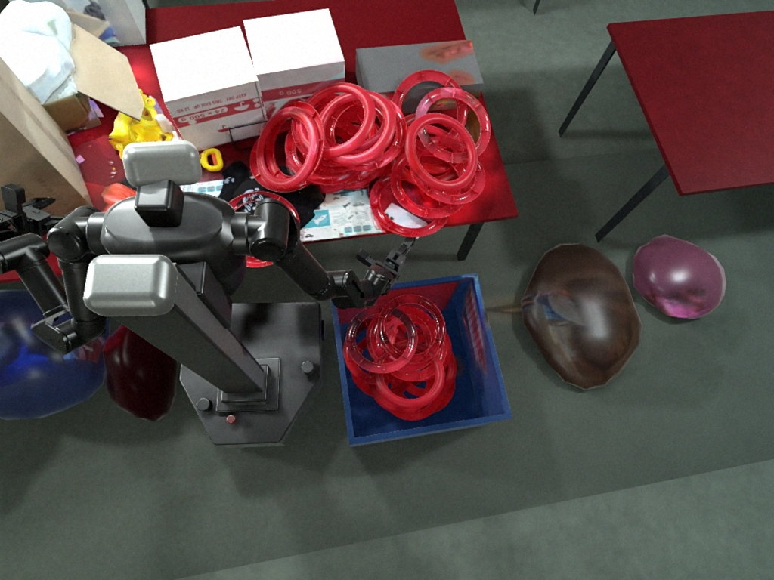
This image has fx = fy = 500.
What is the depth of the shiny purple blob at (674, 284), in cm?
270.0
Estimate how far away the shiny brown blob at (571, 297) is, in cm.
247.9
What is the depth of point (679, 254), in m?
2.566
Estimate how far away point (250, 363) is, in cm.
171.3
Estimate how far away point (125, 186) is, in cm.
176.3
